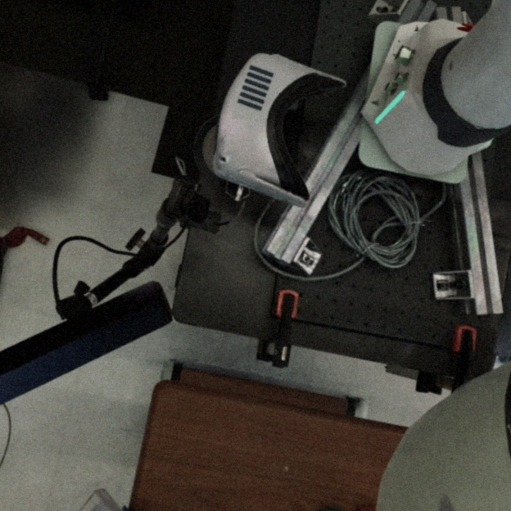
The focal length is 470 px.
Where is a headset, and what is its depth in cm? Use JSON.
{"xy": [237, 152], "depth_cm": 55.8}
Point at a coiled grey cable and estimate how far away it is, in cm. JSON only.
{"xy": [394, 200], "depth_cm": 69.0}
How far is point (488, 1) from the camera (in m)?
0.76
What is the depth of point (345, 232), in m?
0.70
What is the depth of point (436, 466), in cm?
12.4
